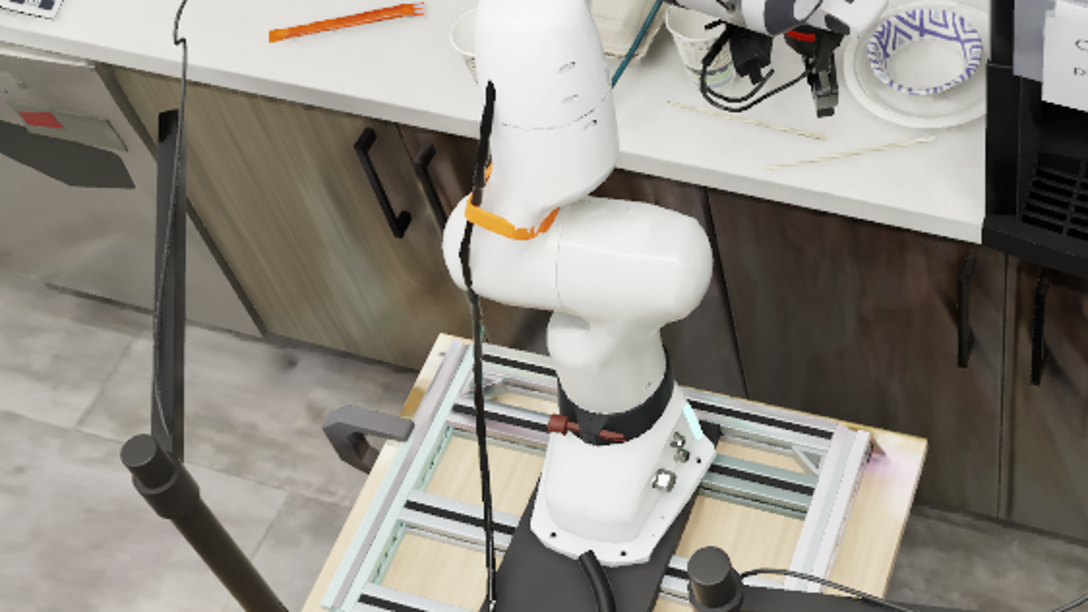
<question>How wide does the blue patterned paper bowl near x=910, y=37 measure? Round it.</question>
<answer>Roughly 15 cm</answer>
